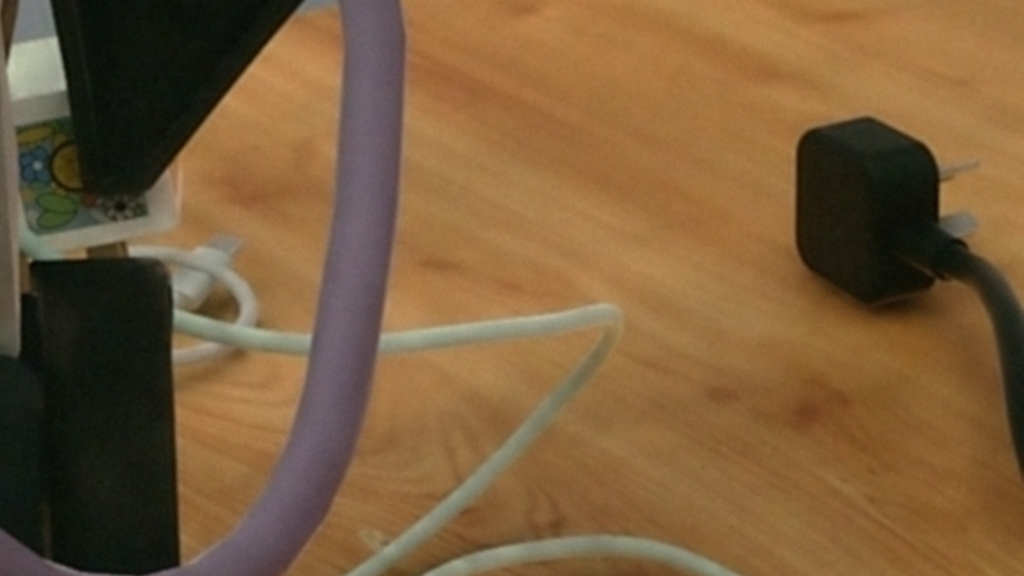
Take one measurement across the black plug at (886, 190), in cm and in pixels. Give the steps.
Real size ≈ 4.0 cm
Opposite edges: (883, 302), (888, 125)
Size in the image = √((888 - 883)² + (302 - 125)²) = 177 px
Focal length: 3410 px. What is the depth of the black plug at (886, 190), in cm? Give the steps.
Depth = focal length × real size / size in the image = 3410 × 4.0 / 177 = 77.1 cm
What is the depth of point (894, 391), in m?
0.724
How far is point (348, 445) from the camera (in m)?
0.325
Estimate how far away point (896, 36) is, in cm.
92.2
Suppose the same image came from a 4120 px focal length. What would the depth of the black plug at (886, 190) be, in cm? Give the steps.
Depth = focal length × real size / size in the image = 4120 × 4.0 / 177 = 93.1 cm
